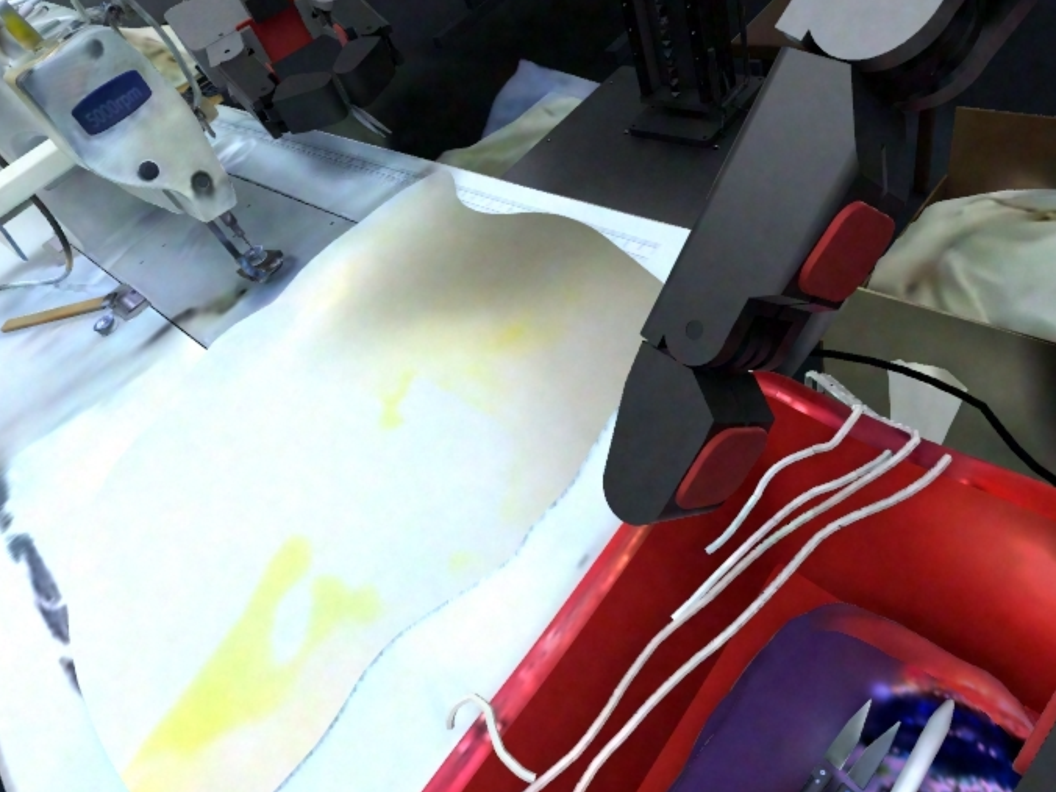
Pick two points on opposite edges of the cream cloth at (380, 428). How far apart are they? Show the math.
Real size ≈ 44.9 cm
Endpoints: (95, 728), (579, 221)
Size in the image = √((579 − 95)² + (728 − 221)²) = 701 px
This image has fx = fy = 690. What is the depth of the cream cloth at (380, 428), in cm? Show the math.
Depth = focal length × real size ÷ size in the image = 690 × 44.9 ÷ 701 = 44.2 cm
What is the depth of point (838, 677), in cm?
37.8
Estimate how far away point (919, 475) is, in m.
0.342
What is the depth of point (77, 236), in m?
0.806
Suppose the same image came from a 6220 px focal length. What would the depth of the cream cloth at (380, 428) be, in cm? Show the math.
Depth = focal length × real size ÷ size in the image = 6220 × 44.9 ÷ 701 = 398.4 cm
